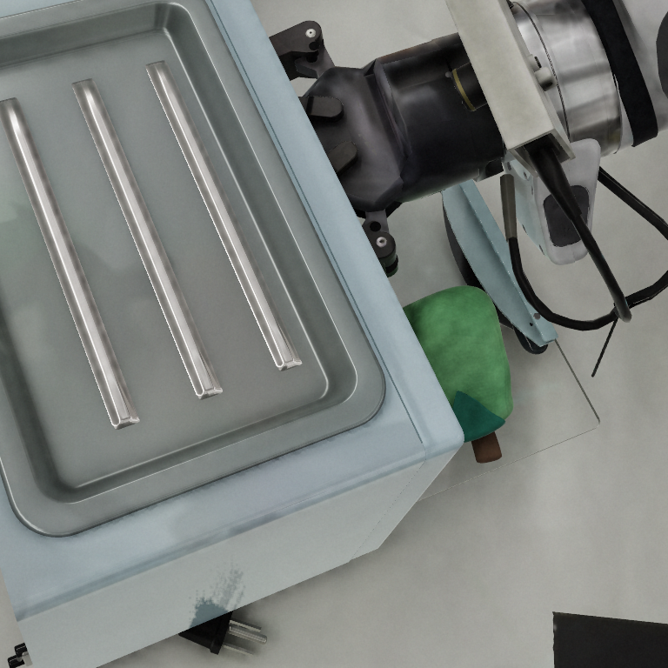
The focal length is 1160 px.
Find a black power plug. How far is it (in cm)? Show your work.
Pixel: (202, 632)
Opposite edges: (214, 653), (233, 617)
Apparent size = sqrt((233 - 214)**2 + (653 - 617)**2) = 41 px
True size ~ 2.0 cm
Distance = focal length * true size / apparent size = 1160 * 2.0 / 41 = 56.6 cm
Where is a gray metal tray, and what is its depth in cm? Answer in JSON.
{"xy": [123, 292], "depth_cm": 47.4}
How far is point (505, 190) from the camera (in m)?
0.56
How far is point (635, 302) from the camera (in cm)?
55.4
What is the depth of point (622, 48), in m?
0.54
